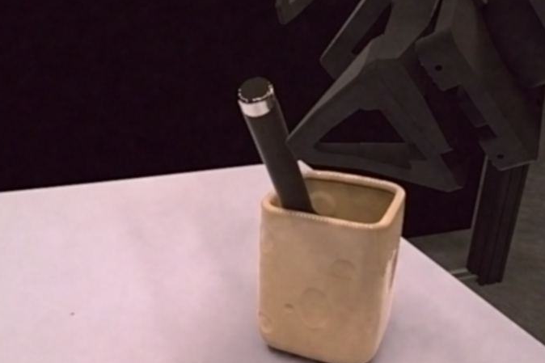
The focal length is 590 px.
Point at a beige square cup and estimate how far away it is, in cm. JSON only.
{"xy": [337, 315], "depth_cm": 36.8}
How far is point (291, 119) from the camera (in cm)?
154.4
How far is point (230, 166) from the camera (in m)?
1.555
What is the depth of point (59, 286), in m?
0.488
